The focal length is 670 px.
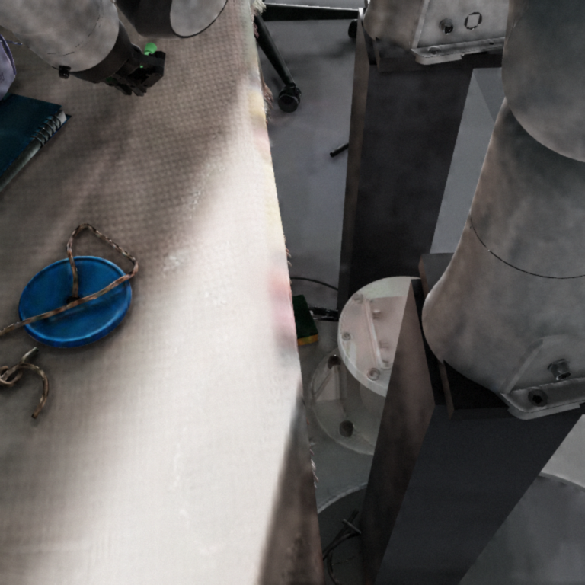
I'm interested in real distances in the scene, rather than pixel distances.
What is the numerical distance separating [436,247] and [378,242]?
0.55 metres

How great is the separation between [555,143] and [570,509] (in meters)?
1.15

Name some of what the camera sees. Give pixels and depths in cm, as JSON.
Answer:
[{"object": "blue round disc", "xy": [91, 315], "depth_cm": 63.2}, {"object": "tangled brown rope", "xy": [71, 259], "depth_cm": 66.4}]

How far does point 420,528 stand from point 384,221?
1.645ft

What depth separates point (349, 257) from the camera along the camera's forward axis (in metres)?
1.24

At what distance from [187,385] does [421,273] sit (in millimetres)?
253

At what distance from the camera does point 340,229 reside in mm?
1717

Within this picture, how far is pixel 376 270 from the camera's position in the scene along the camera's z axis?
4.039 feet

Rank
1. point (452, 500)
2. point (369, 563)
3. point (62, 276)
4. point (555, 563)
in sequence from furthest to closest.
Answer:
point (555, 563) → point (369, 563) → point (452, 500) → point (62, 276)

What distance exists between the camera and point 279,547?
0.51 metres

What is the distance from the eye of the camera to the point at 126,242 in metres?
0.70

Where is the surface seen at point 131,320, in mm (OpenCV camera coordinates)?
(-153, 26, 638)

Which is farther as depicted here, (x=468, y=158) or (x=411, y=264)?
(x=468, y=158)

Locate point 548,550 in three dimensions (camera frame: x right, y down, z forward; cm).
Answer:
(47.0, 47.4, 123.2)

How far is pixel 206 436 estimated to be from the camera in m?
0.56

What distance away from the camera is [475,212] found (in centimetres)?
49.2

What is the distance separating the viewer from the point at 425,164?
103.0 cm

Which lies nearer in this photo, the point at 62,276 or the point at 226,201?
the point at 62,276
